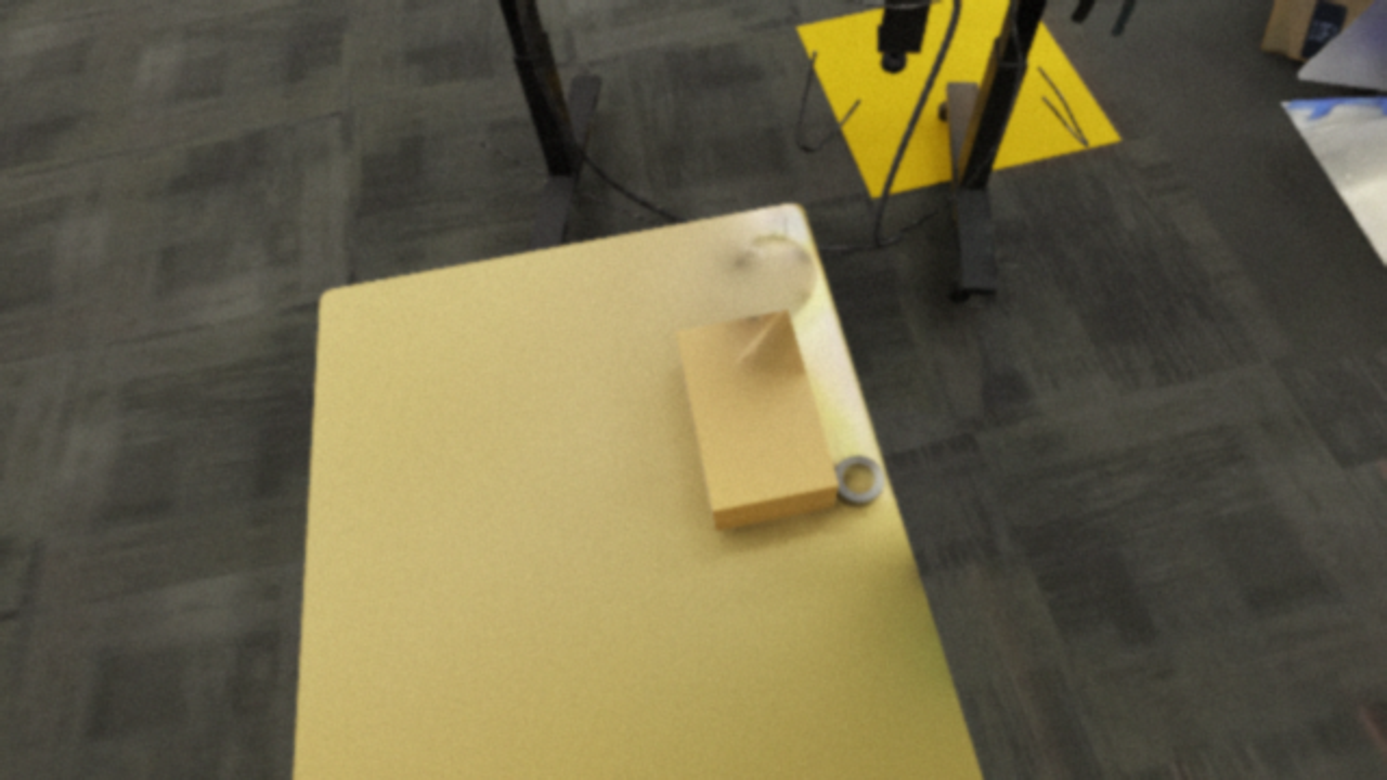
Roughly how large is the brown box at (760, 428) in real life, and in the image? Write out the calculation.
Actual span: about 21.8 cm
Edge pixels: (738, 318), (778, 517)
Span in pixels = sqrt((778 - 738)^2 + (517 - 318)^2) = 203 px
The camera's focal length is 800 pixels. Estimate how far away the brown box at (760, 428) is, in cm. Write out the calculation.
Distance from the camera = focal length * actual span / span in pixels = 800 * 21.8 / 203 = 85.9 cm
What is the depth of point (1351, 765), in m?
1.258
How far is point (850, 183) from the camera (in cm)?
187.8
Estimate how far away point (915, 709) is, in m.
0.737
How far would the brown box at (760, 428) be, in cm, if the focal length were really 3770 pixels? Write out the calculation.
Distance from the camera = focal length * actual span / span in pixels = 3770 * 21.8 / 203 = 404.9 cm
